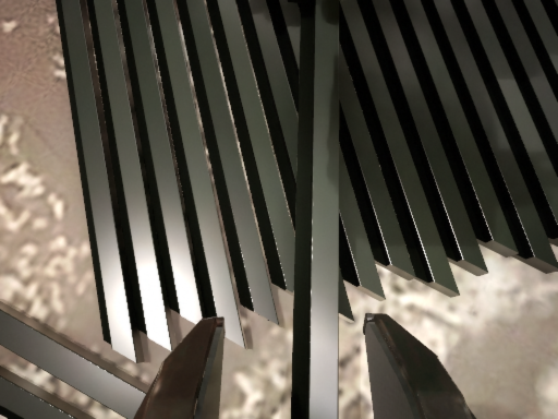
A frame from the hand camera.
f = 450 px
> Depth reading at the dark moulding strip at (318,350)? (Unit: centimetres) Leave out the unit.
12.4
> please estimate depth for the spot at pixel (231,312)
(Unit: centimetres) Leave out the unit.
16.5
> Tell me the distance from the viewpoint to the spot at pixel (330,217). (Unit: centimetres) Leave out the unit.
13.2
